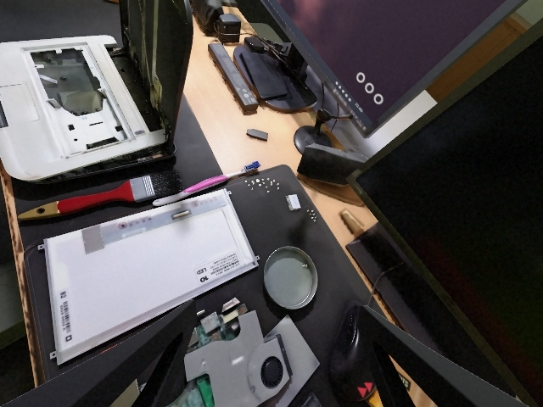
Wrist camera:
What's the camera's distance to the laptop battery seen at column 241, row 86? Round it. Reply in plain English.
From the lens, the laptop battery seen at column 241, row 86 is about 41 cm away.

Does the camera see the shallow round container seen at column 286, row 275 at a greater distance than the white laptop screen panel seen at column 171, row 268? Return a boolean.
true

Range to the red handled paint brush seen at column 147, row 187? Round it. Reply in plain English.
The red handled paint brush seen at column 147, row 187 appears at a camera distance of 28 cm.

